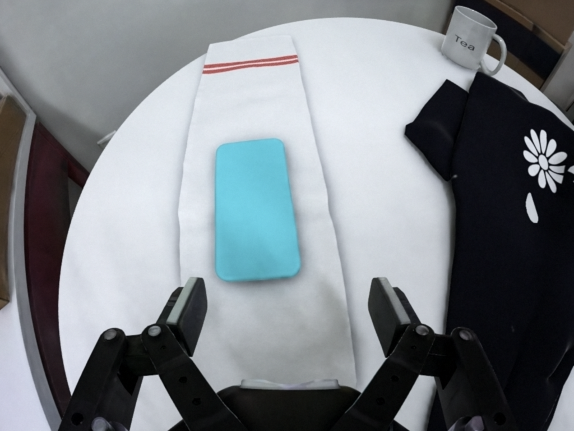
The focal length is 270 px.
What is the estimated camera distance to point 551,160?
26.0cm

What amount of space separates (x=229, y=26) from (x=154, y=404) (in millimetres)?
779

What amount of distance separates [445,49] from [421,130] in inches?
10.17

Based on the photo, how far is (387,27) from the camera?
42.3cm

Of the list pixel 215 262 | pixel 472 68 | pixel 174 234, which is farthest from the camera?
pixel 472 68

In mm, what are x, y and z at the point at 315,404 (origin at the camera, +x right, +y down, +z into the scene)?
(8, 55, 66)

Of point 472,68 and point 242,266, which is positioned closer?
point 242,266

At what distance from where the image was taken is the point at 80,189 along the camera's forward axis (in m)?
0.699

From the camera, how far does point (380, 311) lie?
115mm

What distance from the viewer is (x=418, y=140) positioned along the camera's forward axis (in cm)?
27.3

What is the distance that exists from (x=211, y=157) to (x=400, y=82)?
0.929 feet

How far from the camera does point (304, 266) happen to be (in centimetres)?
22.2

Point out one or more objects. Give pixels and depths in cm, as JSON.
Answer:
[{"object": "phone", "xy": [265, 232], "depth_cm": 22.5}, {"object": "white mug", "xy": [471, 24], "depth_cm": 29.0}]

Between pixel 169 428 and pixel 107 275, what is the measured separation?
0.158 metres

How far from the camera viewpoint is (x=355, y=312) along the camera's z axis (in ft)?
0.686

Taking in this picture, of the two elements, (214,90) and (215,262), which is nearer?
(215,262)

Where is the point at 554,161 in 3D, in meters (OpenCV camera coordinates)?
(0.395, -0.079, 0.258)

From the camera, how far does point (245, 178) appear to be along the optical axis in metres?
0.249
